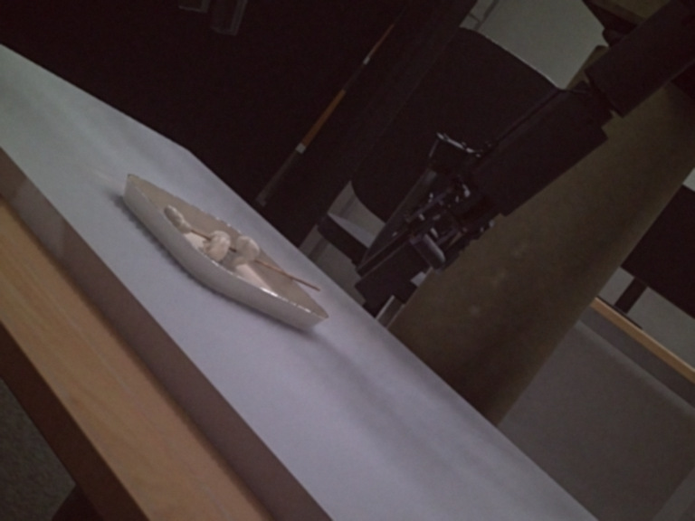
Query: Need to know if pixel (389, 70) is further from the camera than pixel (189, 485).
Result: Yes.
Query: How far is pixel (684, 4) from me, looking through this camera? [millimeters]
Result: 834 millimetres.
Query: Is it the case that pixel (254, 188) is closer to the camera than pixel (500, 249)?
Result: No.
Query: If I'm looking through this camera, how far away is pixel (480, 421)? [millimeters]
Result: 1030 millimetres.
Query: the depth at pixel (567, 192)? [millimeters]
Result: 1127 millimetres.
Query: how far pixel (389, 70) from pixel (567, 192)
[millimeters]
Result: 1250 millimetres.
